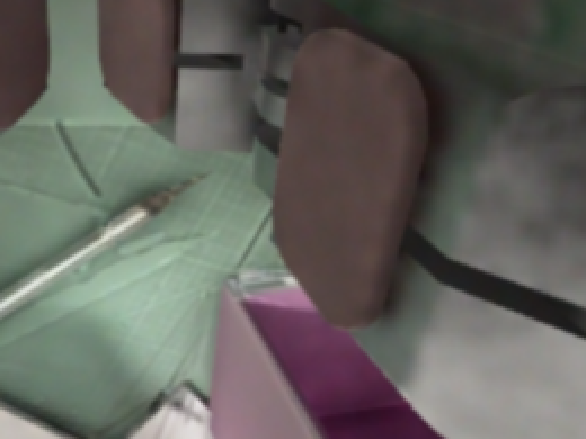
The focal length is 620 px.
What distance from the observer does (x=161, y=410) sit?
31.2 centimetres

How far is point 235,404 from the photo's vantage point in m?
0.292

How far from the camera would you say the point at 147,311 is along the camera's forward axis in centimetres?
28.3

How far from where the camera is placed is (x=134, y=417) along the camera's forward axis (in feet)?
1.036

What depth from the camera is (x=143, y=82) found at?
4.33 inches

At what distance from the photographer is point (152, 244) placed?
0.264 metres

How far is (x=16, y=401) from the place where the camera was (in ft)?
0.909

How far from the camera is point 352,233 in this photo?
67mm
